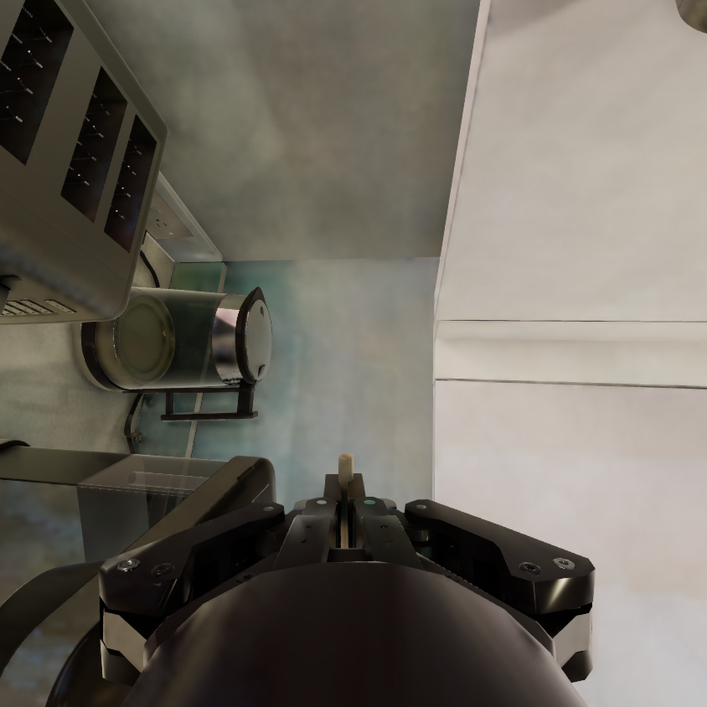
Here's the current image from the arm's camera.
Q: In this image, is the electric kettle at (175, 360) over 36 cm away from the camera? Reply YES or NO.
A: YES
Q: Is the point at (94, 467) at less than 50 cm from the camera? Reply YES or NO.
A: YES
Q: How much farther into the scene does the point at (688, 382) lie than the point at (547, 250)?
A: 7.6 cm
